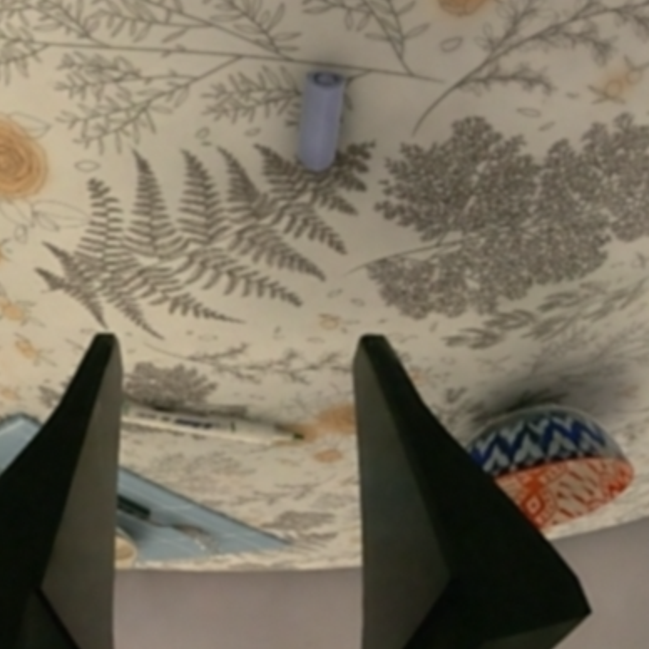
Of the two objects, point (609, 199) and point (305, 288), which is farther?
point (305, 288)

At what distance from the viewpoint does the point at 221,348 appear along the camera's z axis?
0.280 metres

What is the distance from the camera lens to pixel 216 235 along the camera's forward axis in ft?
0.718

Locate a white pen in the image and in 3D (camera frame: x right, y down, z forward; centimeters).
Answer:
(156, 413), at (-9.5, 5.3, 31.8)

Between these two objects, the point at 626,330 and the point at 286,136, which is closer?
the point at 286,136

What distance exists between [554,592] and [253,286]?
0.184m

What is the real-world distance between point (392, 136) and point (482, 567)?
141 mm

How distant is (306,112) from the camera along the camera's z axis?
0.551 feet

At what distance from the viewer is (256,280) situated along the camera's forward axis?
0.240m

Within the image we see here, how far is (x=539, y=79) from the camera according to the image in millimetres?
169

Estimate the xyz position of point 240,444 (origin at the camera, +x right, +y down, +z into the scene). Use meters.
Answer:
(-0.053, 0.078, 0.365)

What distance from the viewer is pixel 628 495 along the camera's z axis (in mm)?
503

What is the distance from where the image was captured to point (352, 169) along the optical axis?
0.196 meters

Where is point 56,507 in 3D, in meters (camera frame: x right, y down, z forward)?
(-0.043, 0.032, 0.086)

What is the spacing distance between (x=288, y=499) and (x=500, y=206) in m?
0.313

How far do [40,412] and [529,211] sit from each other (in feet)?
1.011

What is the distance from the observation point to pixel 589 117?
18.0 centimetres

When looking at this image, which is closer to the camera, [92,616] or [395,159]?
[92,616]
